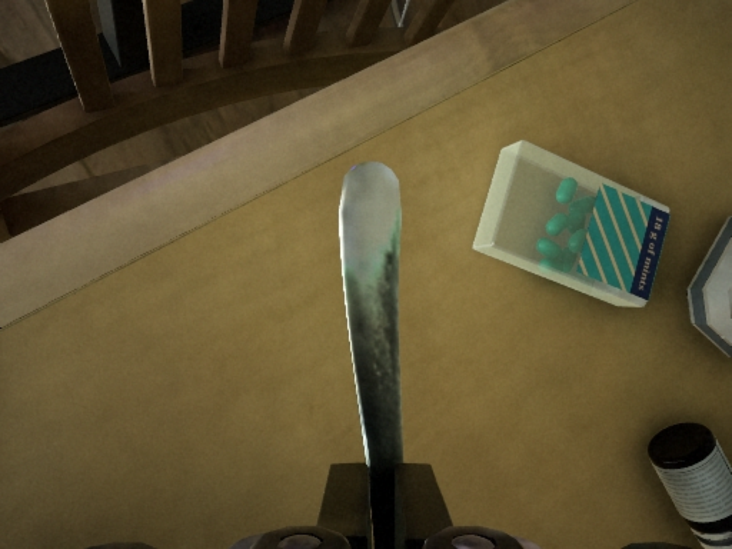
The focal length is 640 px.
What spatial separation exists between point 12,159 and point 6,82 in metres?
0.506

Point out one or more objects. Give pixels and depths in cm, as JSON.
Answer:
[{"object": "small white dropper bottle", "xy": [702, 501], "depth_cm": 24.9}, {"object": "box", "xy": [605, 259], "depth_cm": 24.5}, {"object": "metal utensil", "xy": [381, 243], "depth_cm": 12.3}]

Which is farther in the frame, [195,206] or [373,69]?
[373,69]

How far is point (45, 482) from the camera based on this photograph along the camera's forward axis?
19.7 cm

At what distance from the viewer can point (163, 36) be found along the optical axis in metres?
0.361

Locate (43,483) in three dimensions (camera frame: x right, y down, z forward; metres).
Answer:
(-0.100, 0.065, 0.197)

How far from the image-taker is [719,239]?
0.273 metres

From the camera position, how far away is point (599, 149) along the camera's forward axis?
266 millimetres

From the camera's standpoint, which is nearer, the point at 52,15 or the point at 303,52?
the point at 52,15

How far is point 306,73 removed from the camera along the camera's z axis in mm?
468

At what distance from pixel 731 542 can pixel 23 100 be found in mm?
863

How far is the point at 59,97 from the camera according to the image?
2.692 ft

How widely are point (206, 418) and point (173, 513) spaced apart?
32mm

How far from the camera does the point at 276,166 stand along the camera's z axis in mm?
223

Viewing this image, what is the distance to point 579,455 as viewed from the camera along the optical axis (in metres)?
0.259

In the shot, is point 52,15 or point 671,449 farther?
point 52,15

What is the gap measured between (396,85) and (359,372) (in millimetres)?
152

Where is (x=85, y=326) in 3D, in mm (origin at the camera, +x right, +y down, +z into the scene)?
(-89, 17, 202)
